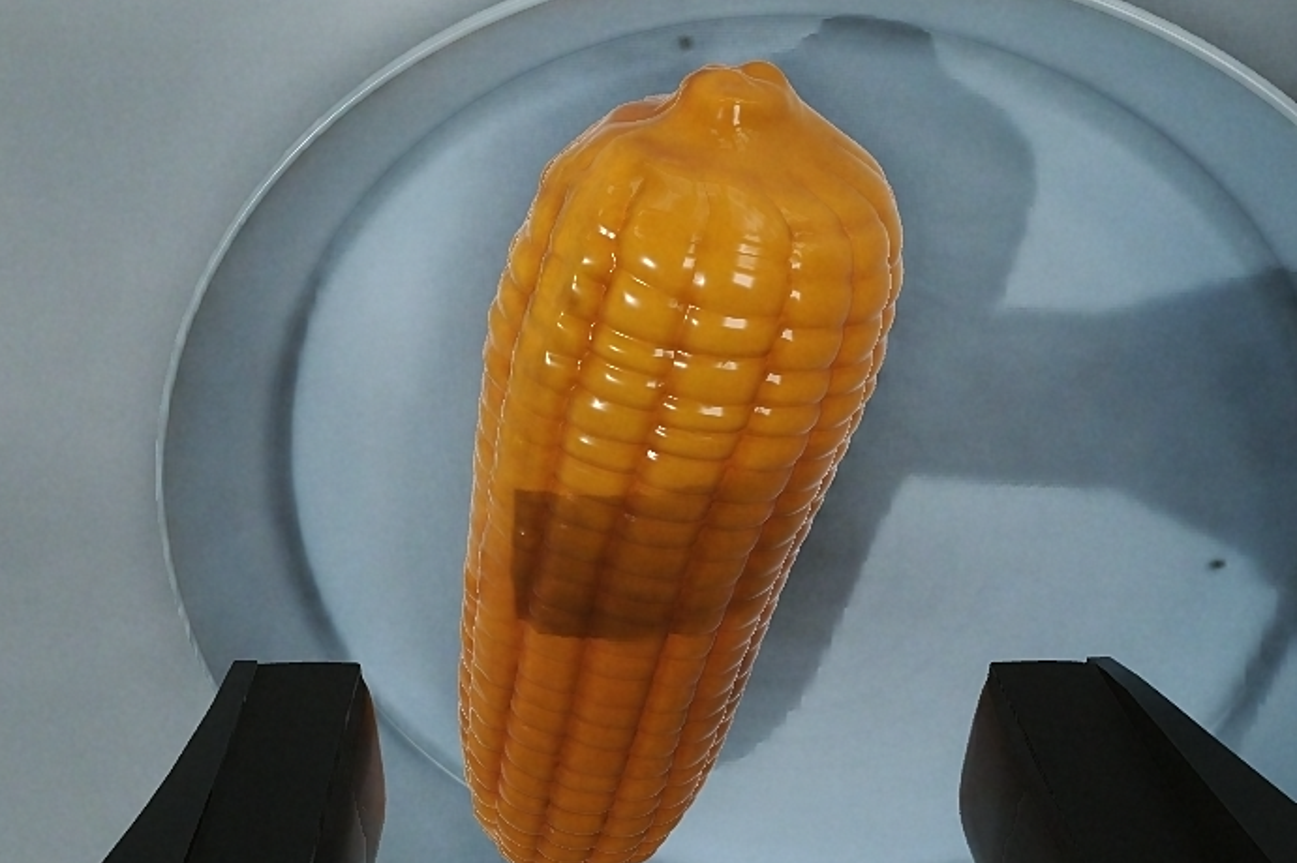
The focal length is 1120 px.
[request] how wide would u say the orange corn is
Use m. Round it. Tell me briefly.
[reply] It's about 0.04 m across.
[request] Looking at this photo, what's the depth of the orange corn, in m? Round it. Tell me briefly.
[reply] Roughly 0.14 m from the viewpoint.
